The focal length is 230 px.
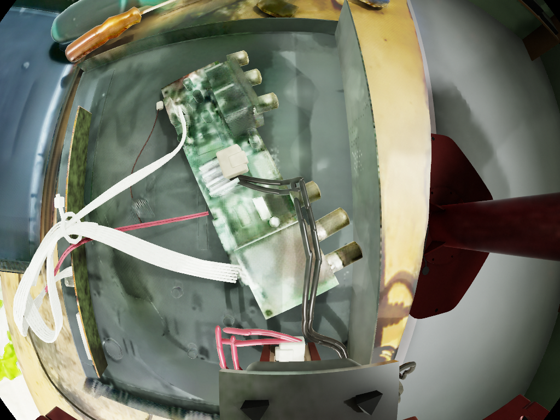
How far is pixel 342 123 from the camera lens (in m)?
0.124

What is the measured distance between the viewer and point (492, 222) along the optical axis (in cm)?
35.4

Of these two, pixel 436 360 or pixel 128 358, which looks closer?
pixel 128 358

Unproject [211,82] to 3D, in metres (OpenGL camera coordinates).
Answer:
(-0.032, 0.060, -0.095)

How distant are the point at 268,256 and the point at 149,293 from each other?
0.083m

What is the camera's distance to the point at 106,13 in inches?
3.94

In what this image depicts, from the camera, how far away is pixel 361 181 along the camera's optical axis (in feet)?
0.352

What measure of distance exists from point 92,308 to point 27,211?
0.381 feet

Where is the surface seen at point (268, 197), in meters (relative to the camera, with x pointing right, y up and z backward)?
(-0.006, 0.007, -0.117)

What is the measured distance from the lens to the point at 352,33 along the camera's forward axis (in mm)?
95

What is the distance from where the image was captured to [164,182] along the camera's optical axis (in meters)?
0.122

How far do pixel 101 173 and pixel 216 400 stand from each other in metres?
0.171

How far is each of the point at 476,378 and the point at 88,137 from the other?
1.930 meters

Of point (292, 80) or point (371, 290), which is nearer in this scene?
point (371, 290)

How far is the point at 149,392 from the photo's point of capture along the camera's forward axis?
0.379 feet

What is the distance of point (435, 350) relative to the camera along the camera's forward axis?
2.742 ft

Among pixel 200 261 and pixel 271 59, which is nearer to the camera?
pixel 200 261
